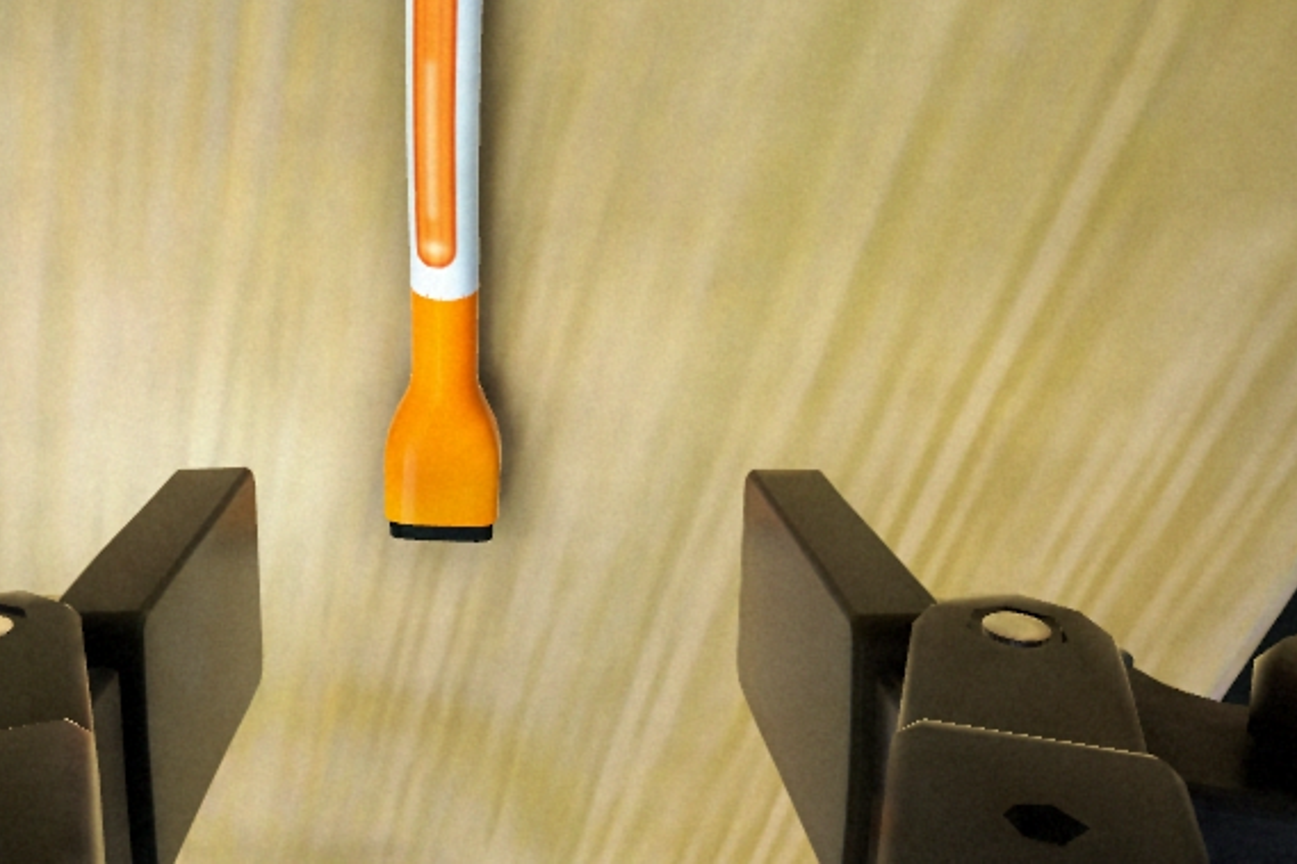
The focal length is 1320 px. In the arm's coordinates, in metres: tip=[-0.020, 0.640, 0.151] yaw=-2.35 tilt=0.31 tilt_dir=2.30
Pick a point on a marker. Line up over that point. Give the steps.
Marker: pixel (445, 270)
Going straight down, the gripper lands at: (512, 206)
Offset right in the picture ≈ -0.009 m
Offset up in the picture ≈ -0.006 m
Picture right, in the arm's axes = (cos(yaw), sin(yaw)) = (cos(-2.35), sin(-2.35)) = (-0.703, -0.711)
Picture up, in the arm's axes = (-sin(yaw), cos(yaw)) = (0.711, -0.703)
Move = offset right × picture right + offset up × picture up = -0.009 × (-0.703, -0.711) + (-0.006) × (0.711, -0.703) = (0.002, 0.011) m
New position = tip + move = (-0.020, 0.640) + (0.002, 0.011) = (-0.018, 0.651) m
Distance to move = √(0.002² + 0.011²) = 0.011 m
Lined up already (within 0.02 m)? 0.011 < 0.02, so yes
